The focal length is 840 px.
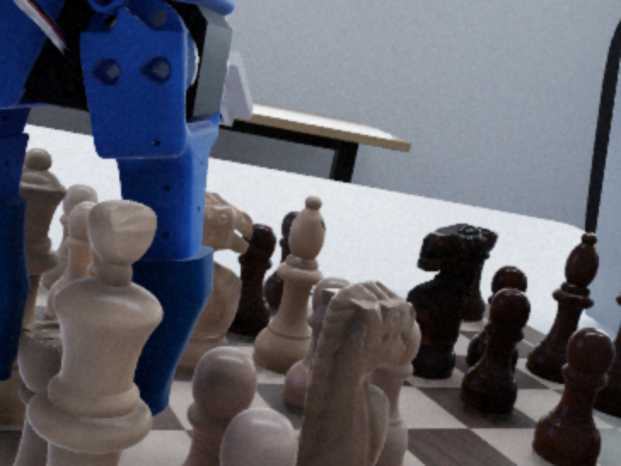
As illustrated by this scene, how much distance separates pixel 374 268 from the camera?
65.3cm

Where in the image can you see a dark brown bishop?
(584, 255)

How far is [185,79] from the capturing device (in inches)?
6.31

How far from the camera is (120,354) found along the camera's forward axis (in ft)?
0.489

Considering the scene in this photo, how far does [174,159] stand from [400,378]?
0.447ft

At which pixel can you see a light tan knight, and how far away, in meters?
[331, 417], 0.222 meters

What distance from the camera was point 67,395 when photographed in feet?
0.490

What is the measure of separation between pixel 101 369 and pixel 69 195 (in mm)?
252

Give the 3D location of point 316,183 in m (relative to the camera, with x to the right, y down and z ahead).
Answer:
(0.007, -0.064, 1.090)

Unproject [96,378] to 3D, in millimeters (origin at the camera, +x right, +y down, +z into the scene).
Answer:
(-38, 26, 149)

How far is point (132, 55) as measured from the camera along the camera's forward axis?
6.16 inches

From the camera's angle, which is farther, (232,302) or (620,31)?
(620,31)

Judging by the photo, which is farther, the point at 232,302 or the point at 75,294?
the point at 232,302

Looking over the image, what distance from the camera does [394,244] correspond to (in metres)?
0.772

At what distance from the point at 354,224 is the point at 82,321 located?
2.289 ft

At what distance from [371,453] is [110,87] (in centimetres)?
12.6

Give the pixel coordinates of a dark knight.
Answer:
(442,299)

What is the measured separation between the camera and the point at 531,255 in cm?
87.6

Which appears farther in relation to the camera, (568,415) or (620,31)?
(620,31)

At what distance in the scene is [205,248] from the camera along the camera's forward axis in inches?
7.52
